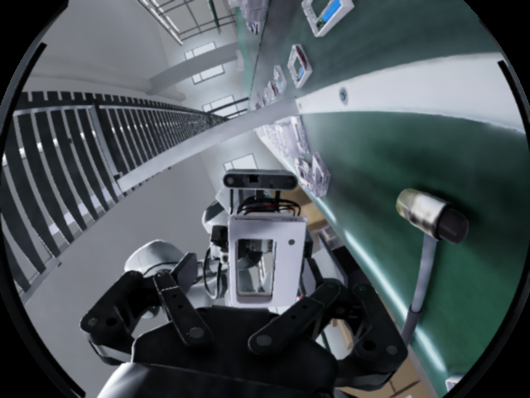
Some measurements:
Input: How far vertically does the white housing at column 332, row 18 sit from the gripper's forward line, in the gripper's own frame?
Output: Go 252 millimeters up.
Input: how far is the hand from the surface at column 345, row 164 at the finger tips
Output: The surface at column 345, row 164 is 231 millimeters away.
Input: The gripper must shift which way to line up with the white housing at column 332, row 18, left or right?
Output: Hmm, right.
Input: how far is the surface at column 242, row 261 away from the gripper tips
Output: Something like 291 millimeters.
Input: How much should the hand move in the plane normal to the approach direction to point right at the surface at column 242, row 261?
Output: It's 45 millimeters left and 134 millimeters down.
